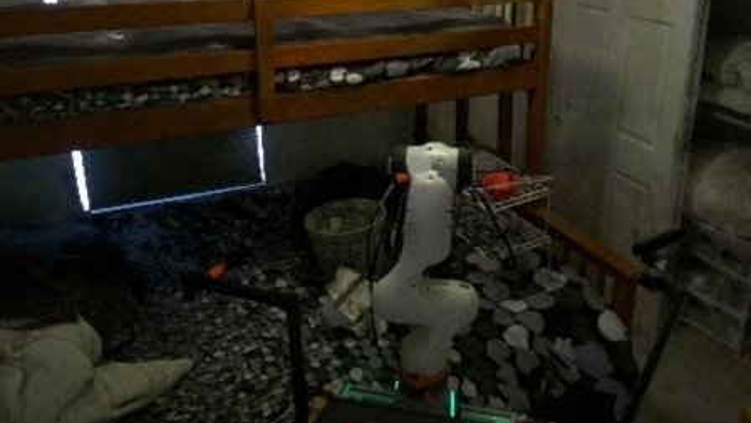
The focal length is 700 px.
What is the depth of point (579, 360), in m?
2.345
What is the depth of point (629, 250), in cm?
351.9
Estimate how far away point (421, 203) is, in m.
1.626
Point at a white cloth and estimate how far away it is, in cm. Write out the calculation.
Position in the image: (346, 311)
Edges: (345, 327), (357, 273)
Size in pixels = sqrt((357 - 345)^2 + (327 - 273)^2) = 55 px
Real size: about 16.6 cm
Distance from the camera = focal length * real size / size in pixels = 700 * 16.6 / 55 = 211.3 cm
